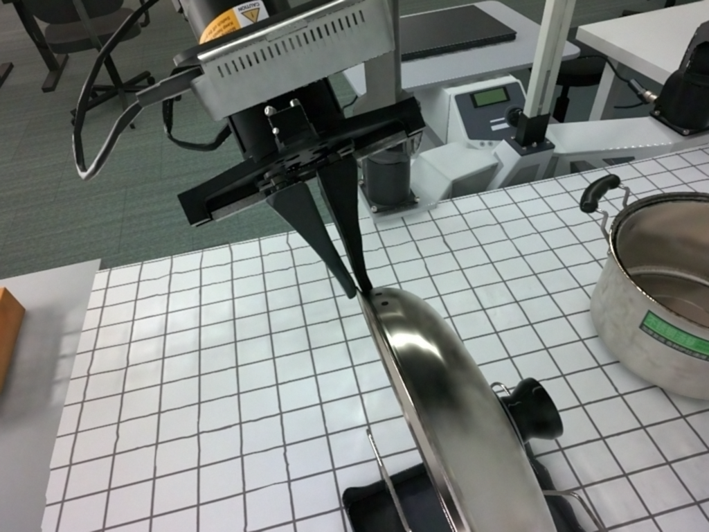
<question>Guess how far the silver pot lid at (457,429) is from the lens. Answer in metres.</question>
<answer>around 0.180 metres</answer>
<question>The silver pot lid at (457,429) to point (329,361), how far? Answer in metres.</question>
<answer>around 0.417 metres</answer>
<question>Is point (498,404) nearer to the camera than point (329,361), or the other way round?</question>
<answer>point (498,404)</answer>
